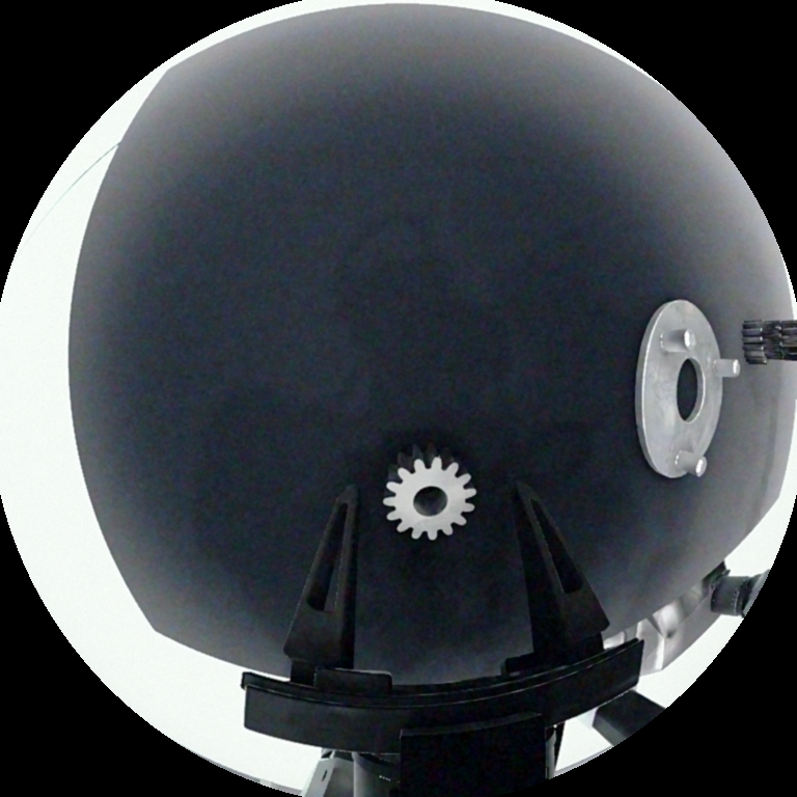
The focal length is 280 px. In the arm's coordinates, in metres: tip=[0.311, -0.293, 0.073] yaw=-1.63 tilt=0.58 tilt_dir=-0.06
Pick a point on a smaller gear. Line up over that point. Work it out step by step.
Smaller gear: at (420, 475)
Where the gripper would land: (429, 468)
Gap right in the picture ≈ -0.006 m
Gap up in the picture ≈ 0.005 m (measured parallel to the ground, though from here the point appears below the landing spot)
Picture right, in the arm's axes = (cos(yaw), sin(yaw)) = (cos(-1.63), sin(-1.63)) = (-0.059, -0.998)
Picture up, in the arm's axes = (-sin(yaw), cos(yaw)) = (0.998, -0.059)
Move = gap right * picture right + gap up * picture up = -0.006 * (-0.059, -0.998) + 0.005 * (0.998, -0.059) = (0.005, 0.006) m
New position = tip + move = (0.311, -0.293) + (0.005, 0.006) = (0.316, -0.287) m
Length of the move = sqrt(0.005^2 + 0.006^2) = 0.008 m
Lined up to begin with (within 0.02 m)? 0.008 < 0.02, so yes
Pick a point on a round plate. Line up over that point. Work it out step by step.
Round plate: at (688, 446)
Where the gripper would land: (429, 468)
Gap right in the picture ≈ 0.213 m
Gap up in the picture ≈ -0.001 m
Picture right, in the arm's axes = (cos(yaw), sin(yaw)) = (cos(-1.63), sin(-1.63)) = (-0.059, -0.998)
Picture up, in the arm's axes = (-sin(yaw), cos(yaw)) = (0.998, -0.059)
Move = gap right * picture right + gap up * picture up = 0.213 * (-0.059, -0.998) + (-0.001) * (0.998, -0.059) = (-0.014, -0.213) m
New position = tip + move = (0.311, -0.293) + (-0.014, -0.213) = (0.297, -0.506) m
Length of the move = sqrt((-0.014)^2 + (-0.213)^2) = 0.213 m
Lined up to begin with (within 0.02 m)? 0.213 >= 0.02, so no
